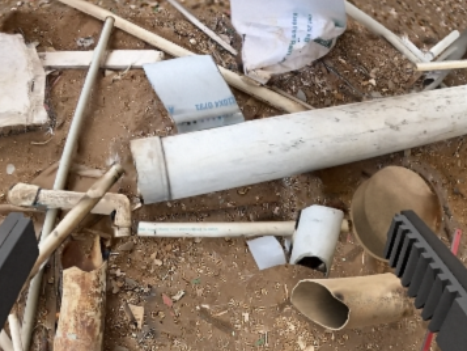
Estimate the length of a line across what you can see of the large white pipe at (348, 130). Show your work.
Physical size ≈ 10.9 cm
Endpoints: (344, 104), (353, 161)
Size in pixels = √((353 - 344)² + (161 - 104)²) = 58 px
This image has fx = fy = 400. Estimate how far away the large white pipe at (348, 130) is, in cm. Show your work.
Distance from the camera = focal length · physical size / size in pixels = 400 · 10.9 / 58 = 75.2 cm
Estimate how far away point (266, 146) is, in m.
0.68
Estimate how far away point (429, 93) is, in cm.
75.8
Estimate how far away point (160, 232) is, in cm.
69.7
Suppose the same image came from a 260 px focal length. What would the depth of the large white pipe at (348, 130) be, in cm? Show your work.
Distance from the camera = focal length · physical size / size in pixels = 260 · 10.9 / 58 = 48.9 cm
